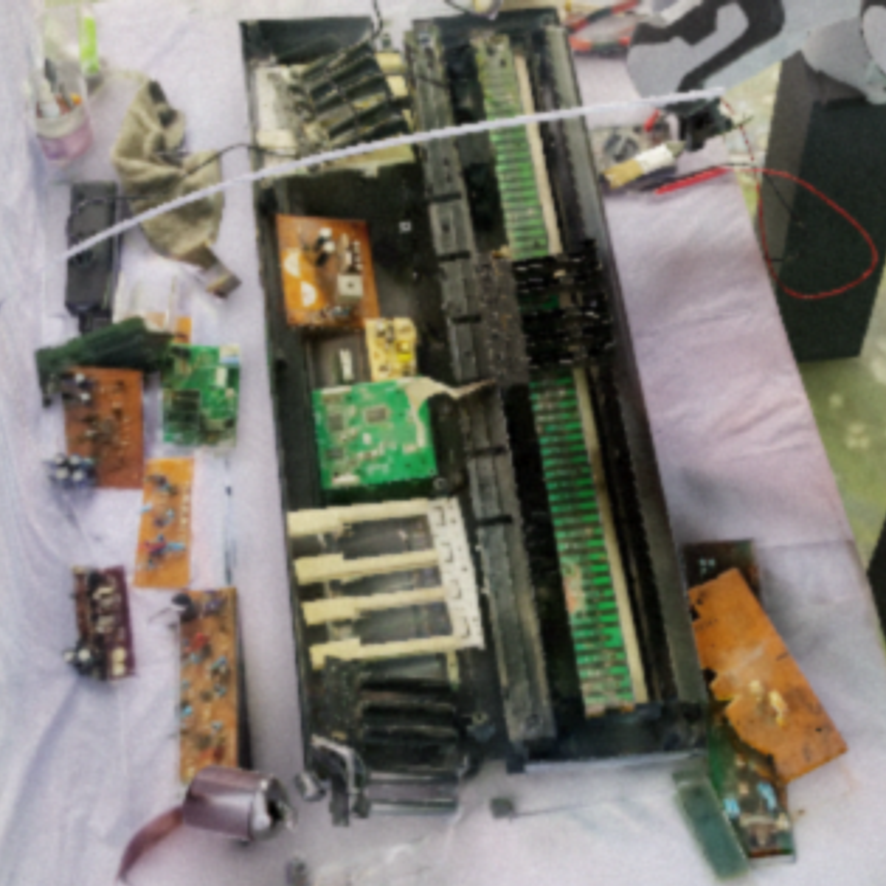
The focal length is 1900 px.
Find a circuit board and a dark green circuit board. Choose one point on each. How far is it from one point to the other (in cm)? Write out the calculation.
Circuit board: at (307, 254), depth ~ 209.2 cm
Dark green circuit board: at (729, 758), depth ~ 180.2 cm
Gap across the image ~ 65.2 cm
Depth gap = 209.2 - 180.2 = 29.0 cm
Distance = sqrt(gap across the image**2 + depth gap**2) = sqrt(65.2**2 + 29.0**2) = 71.4 cm
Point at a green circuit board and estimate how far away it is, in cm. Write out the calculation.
Position in the image: (361, 423)
Edges: (318, 440), (429, 425)
Size in pixels = sqrt((429 - 318)**2 + (440 - 425)**2) = 112 px
Real size ~ 11.8 cm
Depth = focal length * real size / size in pixels = 1900 * 11.8 / 112 = 200.2 cm
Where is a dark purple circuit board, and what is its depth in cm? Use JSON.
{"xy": [113, 586], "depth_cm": 193.8}
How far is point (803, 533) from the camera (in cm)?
191.5
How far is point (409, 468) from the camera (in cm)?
196.5
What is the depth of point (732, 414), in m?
1.988
